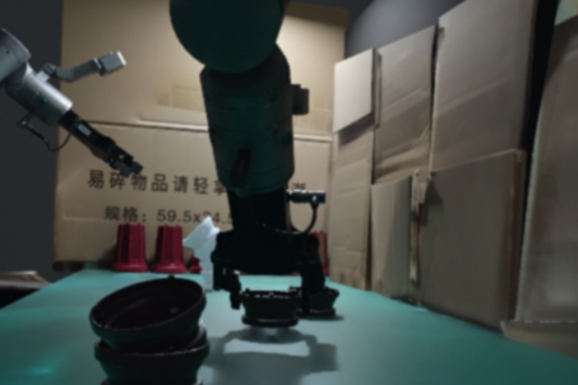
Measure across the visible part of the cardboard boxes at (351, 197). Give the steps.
Actual span ≈ 41.1 cm
Edge pixels: (350, 286), (354, 56)
Apparent span = √((354 − 350)² + (286 − 56)²) = 230 px
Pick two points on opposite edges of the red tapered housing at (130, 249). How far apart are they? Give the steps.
Actual span ≈ 10.2 cm
Edge pixels: (130, 223), (130, 272)
Apparent span = 272 − 223 = 49 px
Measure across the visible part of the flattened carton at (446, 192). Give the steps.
Actual span ≈ 38.0 cm
Edge pixels: (438, 313), (459, 3)
Apparent span = √((459 − 438)² + (313 − 3)²) = 311 px
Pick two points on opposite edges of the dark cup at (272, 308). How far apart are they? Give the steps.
Actual span ≈ 4.8 cm
Edge pixels: (243, 307), (297, 309)
Apparent span = √((297 − 243)² + (309 − 307)²) = 54 px
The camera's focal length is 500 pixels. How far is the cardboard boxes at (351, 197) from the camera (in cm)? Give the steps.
Depth = focal length × actual span / apparent span = 500 × 41.1 / 230 = 89.3 cm
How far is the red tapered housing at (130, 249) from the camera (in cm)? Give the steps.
Depth = focal length × actual span / apparent span = 500 × 10.2 / 49 = 104.1 cm
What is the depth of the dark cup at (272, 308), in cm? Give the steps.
Depth = focal length × actual span / apparent span = 500 × 4.8 / 54 = 44.4 cm
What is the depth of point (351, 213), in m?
0.916
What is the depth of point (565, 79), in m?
0.451
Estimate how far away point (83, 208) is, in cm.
105.2
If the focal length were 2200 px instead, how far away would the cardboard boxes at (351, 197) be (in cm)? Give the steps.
Depth = focal length × actual span / apparent span = 2200 × 41.1 / 230 = 393.1 cm
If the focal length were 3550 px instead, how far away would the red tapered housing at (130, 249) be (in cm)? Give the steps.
Depth = focal length × actual span / apparent span = 3550 × 10.2 / 49 = 739.0 cm
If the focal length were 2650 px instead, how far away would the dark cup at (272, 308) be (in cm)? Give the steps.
Depth = focal length × actual span / apparent span = 2650 × 4.8 / 54 = 235.6 cm
